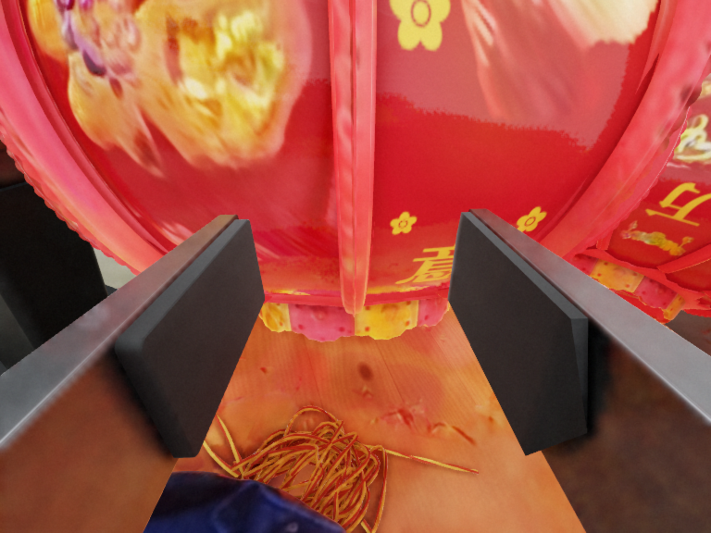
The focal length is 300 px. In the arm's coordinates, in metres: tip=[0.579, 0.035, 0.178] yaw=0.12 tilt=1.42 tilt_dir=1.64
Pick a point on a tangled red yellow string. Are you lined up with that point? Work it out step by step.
Tangled red yellow string: at (334, 477)
Spot straight below the gripper: (265, 521)
Error right in the image ≈ 0.059 m
Error up in the image ≈ 0.040 m
Image right, in the arm's axes = (cos(yaw), sin(yaw)) = (cos(0.12), sin(0.12)) = (0.993, 0.120)
Image up, in the arm's axes = (-sin(yaw), cos(yaw)) = (-0.120, 0.993)
Move = error right · image right + error up · image up = 0.059 · (0.993, 0.120) + 0.040 · (-0.120, 0.993) = (0.054, 0.047) m
New position = tip + move = (0.579, 0.035) + (0.054, 0.047) = (0.633, 0.082) m
Length of the move = √(0.054² + 0.047²) = 0.072 m
Lined up (within 0.02 m)? 0.072 ≥ 0.02, so no
